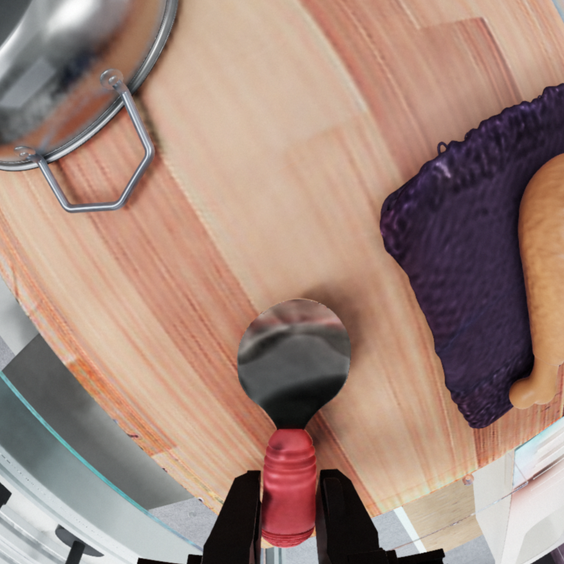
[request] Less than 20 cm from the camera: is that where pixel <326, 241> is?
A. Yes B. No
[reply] A
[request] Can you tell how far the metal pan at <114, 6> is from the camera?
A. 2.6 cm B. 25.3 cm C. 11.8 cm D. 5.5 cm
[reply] D
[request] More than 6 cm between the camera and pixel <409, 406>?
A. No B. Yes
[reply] B
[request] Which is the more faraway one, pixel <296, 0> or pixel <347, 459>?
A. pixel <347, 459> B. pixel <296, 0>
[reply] A
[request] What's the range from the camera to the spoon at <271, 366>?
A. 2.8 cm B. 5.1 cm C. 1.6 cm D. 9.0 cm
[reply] D
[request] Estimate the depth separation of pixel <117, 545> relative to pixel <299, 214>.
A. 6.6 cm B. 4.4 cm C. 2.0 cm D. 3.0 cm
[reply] A
